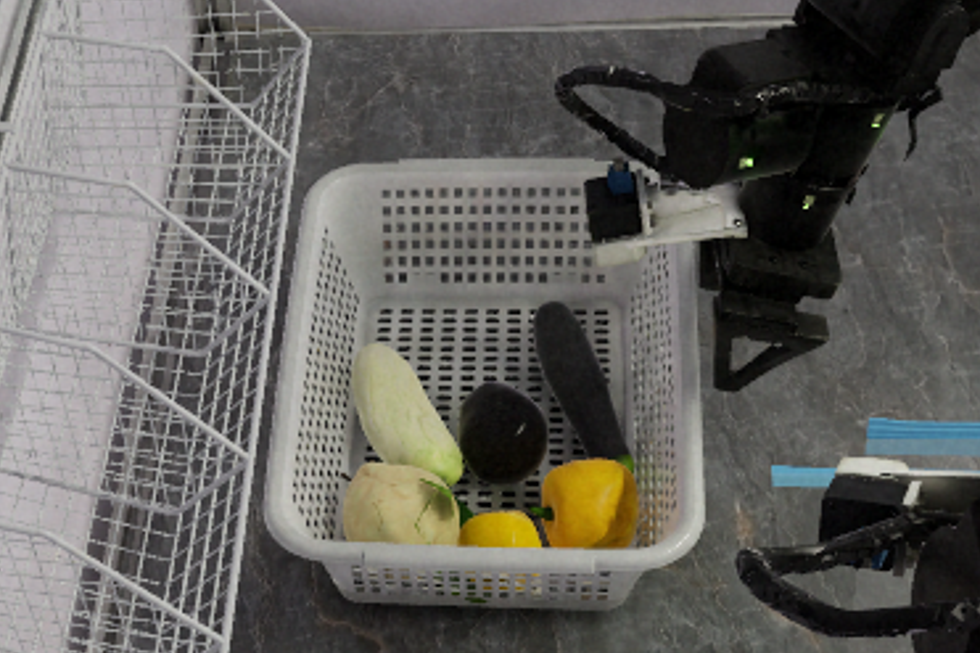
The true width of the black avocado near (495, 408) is 0.2 feet.
